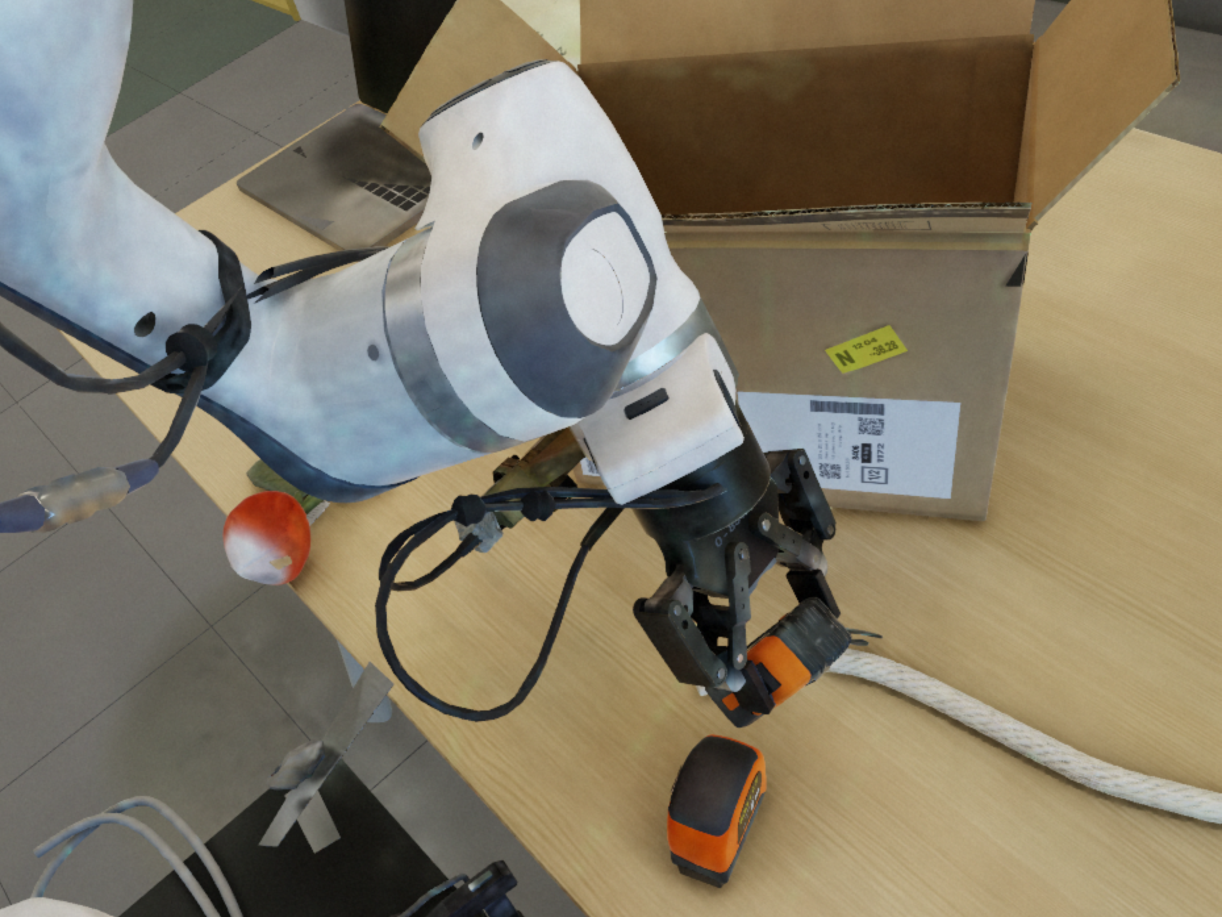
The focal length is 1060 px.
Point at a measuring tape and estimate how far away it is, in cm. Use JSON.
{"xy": [803, 658], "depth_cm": 57.7}
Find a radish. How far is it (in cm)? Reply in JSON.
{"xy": [259, 551], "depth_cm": 87.6}
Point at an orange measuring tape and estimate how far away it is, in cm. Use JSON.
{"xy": [712, 820], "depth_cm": 62.5}
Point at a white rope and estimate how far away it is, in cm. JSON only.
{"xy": [980, 716], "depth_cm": 68.9}
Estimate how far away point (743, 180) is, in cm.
86.1
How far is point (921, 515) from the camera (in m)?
0.813
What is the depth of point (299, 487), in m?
0.476
